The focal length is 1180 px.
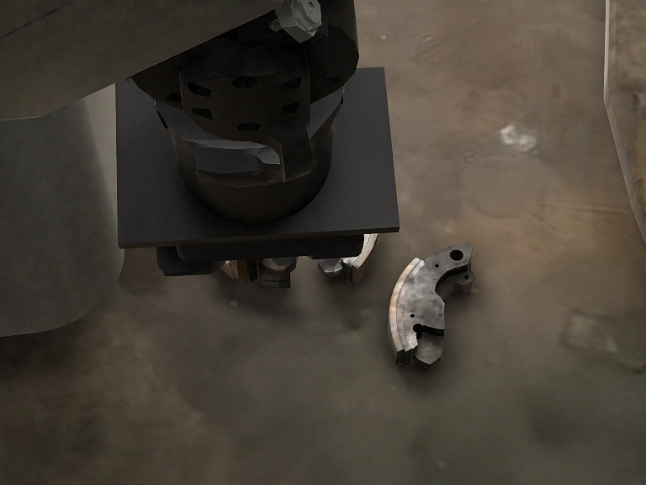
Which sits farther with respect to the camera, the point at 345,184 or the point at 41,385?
the point at 41,385

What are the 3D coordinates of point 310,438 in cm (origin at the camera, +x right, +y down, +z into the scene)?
(-0.7, 11.1, 67.0)

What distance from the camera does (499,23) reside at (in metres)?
0.866

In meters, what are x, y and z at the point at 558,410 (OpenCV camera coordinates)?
(0.136, 0.096, 0.678)

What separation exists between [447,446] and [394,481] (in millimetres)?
37

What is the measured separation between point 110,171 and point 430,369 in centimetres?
21.8

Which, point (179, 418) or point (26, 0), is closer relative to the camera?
point (26, 0)

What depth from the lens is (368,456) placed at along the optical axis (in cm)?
66.3

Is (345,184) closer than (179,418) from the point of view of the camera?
Yes

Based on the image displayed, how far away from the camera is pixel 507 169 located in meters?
0.784

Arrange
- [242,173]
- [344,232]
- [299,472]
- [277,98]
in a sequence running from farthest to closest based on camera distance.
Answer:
1. [299,472]
2. [344,232]
3. [242,173]
4. [277,98]

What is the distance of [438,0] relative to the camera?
0.881m

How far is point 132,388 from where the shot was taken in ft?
2.263

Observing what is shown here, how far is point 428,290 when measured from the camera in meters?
0.704

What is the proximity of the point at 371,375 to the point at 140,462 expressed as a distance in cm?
14.2

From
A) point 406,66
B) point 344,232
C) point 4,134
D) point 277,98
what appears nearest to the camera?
point 277,98

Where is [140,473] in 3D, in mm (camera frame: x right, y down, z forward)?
(-102, 129, 658)

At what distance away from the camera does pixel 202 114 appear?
321mm

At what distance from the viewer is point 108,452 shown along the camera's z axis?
666 mm

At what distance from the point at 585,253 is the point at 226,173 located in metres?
0.431

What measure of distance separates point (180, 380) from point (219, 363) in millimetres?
25

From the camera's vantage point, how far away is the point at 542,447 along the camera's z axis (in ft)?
2.181

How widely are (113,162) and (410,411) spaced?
223 mm
